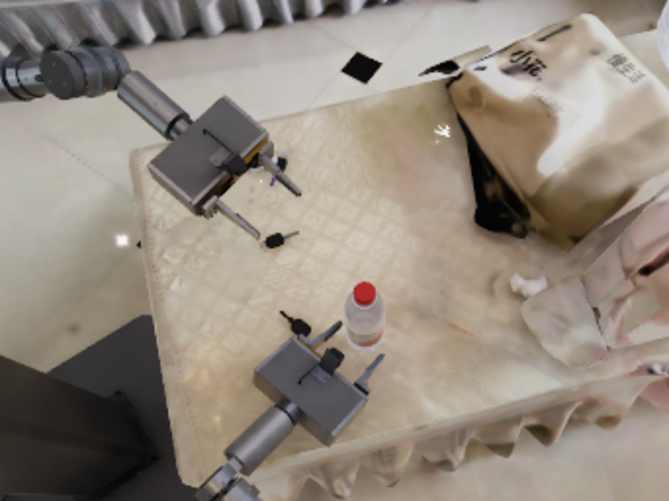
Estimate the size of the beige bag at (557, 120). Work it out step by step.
True size ~ 34.0 cm
Endpoints: (485, 170), (641, 63)
Apparent size = sqrt((641 - 485)**2 + (170 - 63)**2) = 189 px
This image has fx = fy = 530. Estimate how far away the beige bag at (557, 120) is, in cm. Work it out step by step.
Depth = focal length * true size / apparent size = 530 * 34.0 / 189 = 95.3 cm
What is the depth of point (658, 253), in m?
0.77
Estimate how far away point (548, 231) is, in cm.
93.8
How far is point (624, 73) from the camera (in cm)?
97.4
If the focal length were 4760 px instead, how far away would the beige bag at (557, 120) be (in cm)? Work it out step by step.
Depth = focal length * true size / apparent size = 4760 * 34.0 / 189 = 856.3 cm
